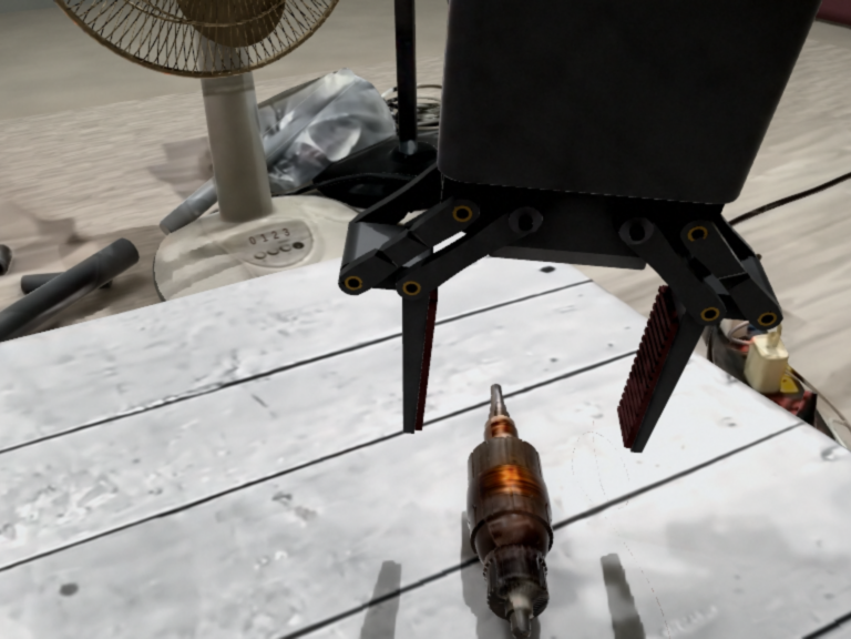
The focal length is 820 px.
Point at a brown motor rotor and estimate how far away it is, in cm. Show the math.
Position in the image: (510, 539)
Opposite edges: (466, 516), (550, 506)
Apparent size = √((550 - 466)² + (516 - 506)²) = 85 px
Actual size ≈ 3.5 cm
Distance = focal length × actual size / apparent size = 820 × 3.5 / 85 = 33.8 cm
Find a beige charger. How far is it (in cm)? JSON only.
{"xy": [767, 345], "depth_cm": 83.6}
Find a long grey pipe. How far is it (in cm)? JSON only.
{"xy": [123, 257], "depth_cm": 112.3}
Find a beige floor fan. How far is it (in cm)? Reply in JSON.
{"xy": [227, 257], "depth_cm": 113.4}
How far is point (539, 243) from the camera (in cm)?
26.8
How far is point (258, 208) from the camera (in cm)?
123.2
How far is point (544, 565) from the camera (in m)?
0.320
